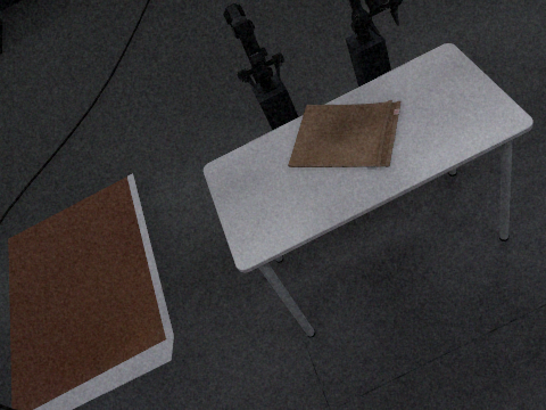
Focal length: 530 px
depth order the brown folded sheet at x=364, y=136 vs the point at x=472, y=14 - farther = point at x=472, y=14
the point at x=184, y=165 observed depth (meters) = 3.51
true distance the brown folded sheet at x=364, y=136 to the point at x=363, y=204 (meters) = 0.32
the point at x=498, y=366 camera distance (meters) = 2.18
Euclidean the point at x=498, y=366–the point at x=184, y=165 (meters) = 2.24
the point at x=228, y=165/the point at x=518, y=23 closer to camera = point at x=228, y=165
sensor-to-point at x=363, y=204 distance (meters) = 1.89
